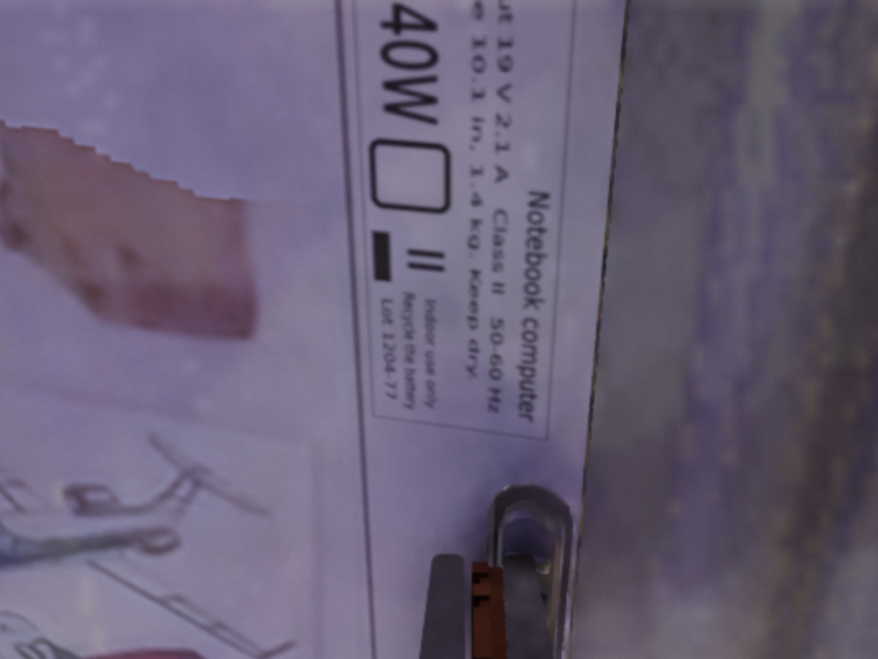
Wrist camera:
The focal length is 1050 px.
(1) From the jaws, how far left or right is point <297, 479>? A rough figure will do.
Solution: left: 1 inch
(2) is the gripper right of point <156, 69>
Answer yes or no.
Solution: yes
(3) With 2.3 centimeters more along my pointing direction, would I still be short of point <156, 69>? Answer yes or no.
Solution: no
